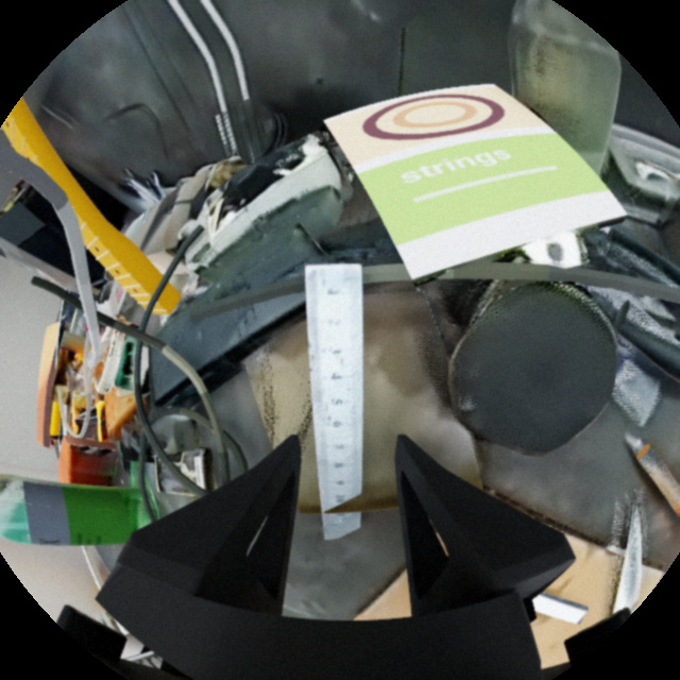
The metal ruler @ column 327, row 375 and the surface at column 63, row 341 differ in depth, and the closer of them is the metal ruler @ column 327, row 375.
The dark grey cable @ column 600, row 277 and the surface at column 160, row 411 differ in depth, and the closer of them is the dark grey cable @ column 600, row 277.
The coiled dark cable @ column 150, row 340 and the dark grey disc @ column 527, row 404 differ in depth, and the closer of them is the dark grey disc.
